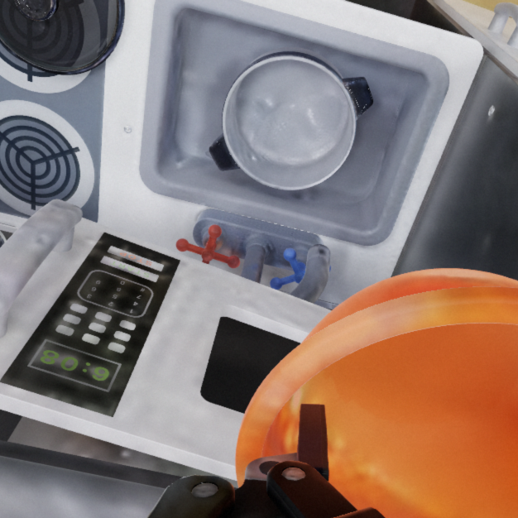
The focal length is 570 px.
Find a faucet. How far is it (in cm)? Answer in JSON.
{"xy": [314, 275], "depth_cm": 43.2}
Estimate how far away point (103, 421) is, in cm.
23.9
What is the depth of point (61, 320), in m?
0.273
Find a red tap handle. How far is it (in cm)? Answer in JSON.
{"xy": [215, 233], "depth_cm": 51.1}
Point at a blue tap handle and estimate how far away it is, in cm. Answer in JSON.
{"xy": [299, 274], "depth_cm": 53.2}
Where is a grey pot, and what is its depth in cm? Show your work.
Position in the image: (282, 119)
Endpoints: (260, 182), (320, 55)
Size in pixels = sqrt((320 - 260)**2 + (182 - 55)**2) = 140 px
True size ~ 12.8 cm
Distance from the camera = focal length * true size / size in pixels = 570 * 12.8 / 140 = 52.1 cm
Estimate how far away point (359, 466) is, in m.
0.190
